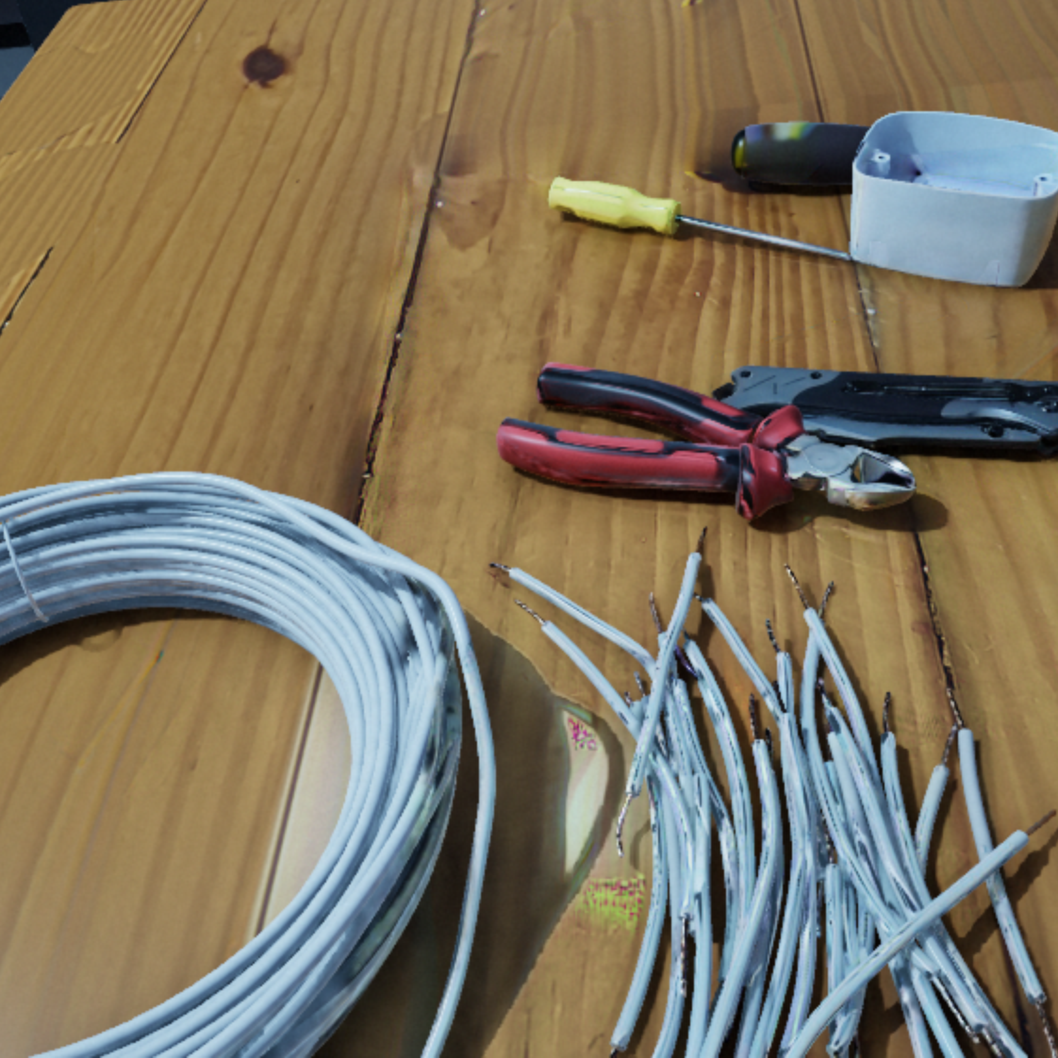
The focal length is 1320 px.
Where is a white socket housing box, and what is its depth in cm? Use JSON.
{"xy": [943, 168], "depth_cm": 60.9}
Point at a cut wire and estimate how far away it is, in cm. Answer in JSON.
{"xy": [974, 874], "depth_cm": 35.1}
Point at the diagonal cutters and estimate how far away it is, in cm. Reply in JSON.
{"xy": [781, 462], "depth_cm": 47.6}
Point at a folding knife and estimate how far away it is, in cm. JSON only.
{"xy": [887, 421], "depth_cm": 49.6}
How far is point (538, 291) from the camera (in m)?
0.614
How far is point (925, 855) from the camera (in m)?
0.366
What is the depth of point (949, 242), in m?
0.562
